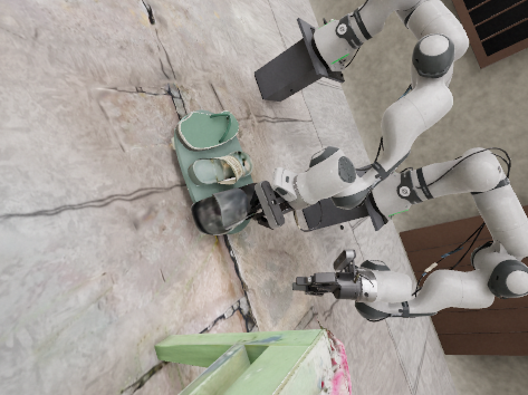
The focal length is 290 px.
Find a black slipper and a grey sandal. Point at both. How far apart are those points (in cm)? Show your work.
Black slipper: at (229, 203), depth ≈ 78.6 cm
Grey sandal: at (202, 176), depth ≈ 79.2 cm
Gap across the image ≈ 10.4 cm
Depth gap = 79.2 − 78.6 = 0.6 cm
Total distance = √(gap across the image² + depth gap²) = √(10.4² + 0.6²) = 10.4 cm
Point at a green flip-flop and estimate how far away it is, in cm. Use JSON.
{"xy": [197, 126], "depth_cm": 84.2}
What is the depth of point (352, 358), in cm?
118.6
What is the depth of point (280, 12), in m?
1.76
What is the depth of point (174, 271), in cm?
72.0
